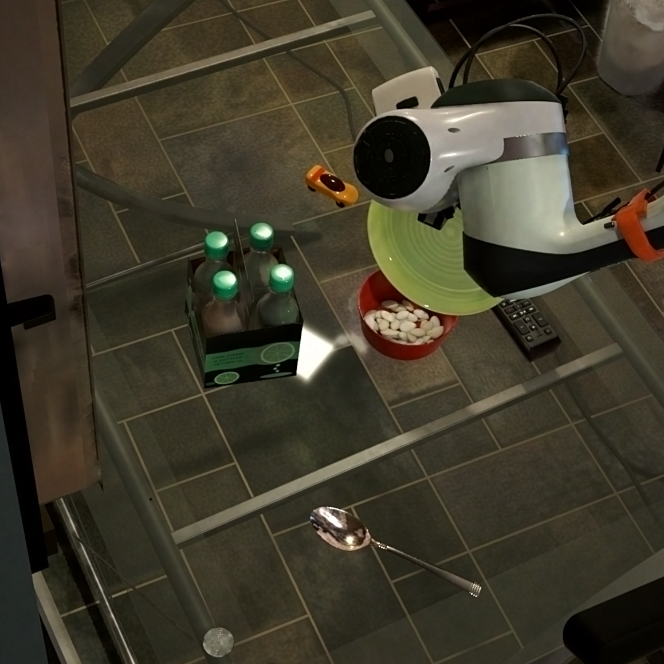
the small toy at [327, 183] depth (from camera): 1.7m
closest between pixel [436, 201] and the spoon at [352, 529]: Pixel [436, 201]
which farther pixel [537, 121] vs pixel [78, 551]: Pixel [78, 551]
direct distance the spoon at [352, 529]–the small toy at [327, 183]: 0.5m
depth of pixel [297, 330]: 1.5m
